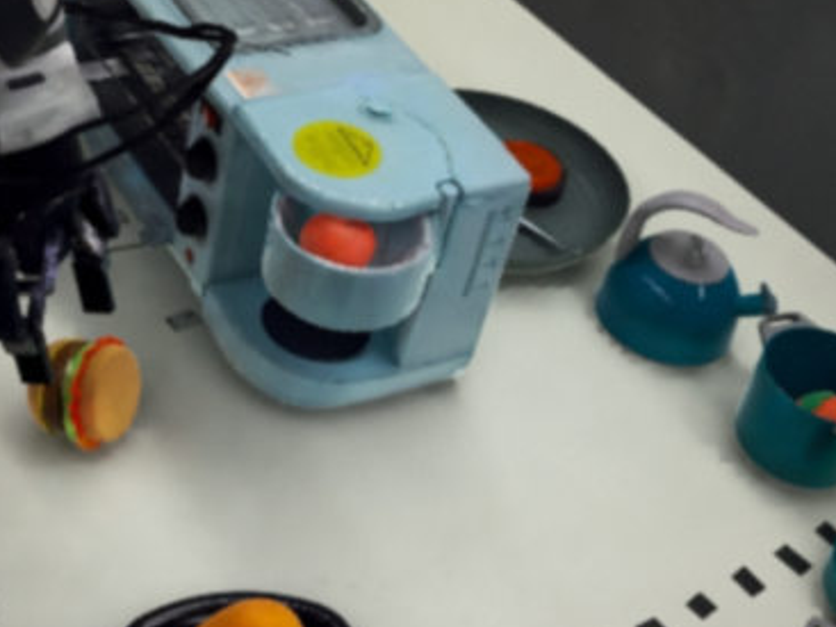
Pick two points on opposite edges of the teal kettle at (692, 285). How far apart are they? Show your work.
True size ≈ 12.7 cm
Opposite edges: (617, 248), (753, 316)
Size in the image = √((753 − 617)² + (316 − 248)²) = 152 px
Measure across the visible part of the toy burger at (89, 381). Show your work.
True size ≈ 7.7 cm
Opposite edges: (63, 435), (112, 337)
Size in the image = √((112 − 63)² + (435 − 337)²) = 110 px
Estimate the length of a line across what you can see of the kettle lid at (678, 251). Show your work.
True size ≈ 7.0 cm
Opposite edges: (651, 238), (726, 275)
Size in the image = √((726 − 651)² + (275 − 238)²) = 84 px
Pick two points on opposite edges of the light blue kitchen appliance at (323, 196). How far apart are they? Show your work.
True size ≈ 26.1 cm
Opposite edges: (205, 323), (437, 74)
Size in the image = √((437 − 205)² + (323 − 74)²) = 340 px
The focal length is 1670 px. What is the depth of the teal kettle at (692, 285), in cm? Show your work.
Distance from the camera = focal length × true size ÷ size in the image = 1670 × 12.7 ÷ 152 = 139.5 cm
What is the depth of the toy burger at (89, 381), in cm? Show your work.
Distance from the camera = focal length × true size ÷ size in the image = 1670 × 7.7 ÷ 110 = 116.9 cm
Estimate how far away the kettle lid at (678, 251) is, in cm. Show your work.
Distance from the camera = focal length × true size ÷ size in the image = 1670 × 7.0 ÷ 84 = 139.2 cm
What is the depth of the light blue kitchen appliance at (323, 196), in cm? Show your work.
Distance from the camera = focal length × true size ÷ size in the image = 1670 × 26.1 ÷ 340 = 128.2 cm
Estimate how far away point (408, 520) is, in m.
1.216
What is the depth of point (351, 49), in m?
1.283
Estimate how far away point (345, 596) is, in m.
1.152
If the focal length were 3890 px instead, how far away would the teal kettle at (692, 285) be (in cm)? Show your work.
Distance from the camera = focal length × true size ÷ size in the image = 3890 × 12.7 ÷ 152 = 325.0 cm
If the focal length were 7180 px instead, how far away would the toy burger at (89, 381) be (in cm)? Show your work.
Distance from the camera = focal length × true size ÷ size in the image = 7180 × 7.7 ÷ 110 = 502.6 cm
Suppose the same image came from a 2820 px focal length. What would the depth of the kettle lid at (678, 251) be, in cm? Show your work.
Distance from the camera = focal length × true size ÷ size in the image = 2820 × 7.0 ÷ 84 = 235.0 cm
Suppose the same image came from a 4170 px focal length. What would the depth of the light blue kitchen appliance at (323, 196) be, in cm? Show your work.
Distance from the camera = focal length × true size ÷ size in the image = 4170 × 26.1 ÷ 340 = 320.1 cm
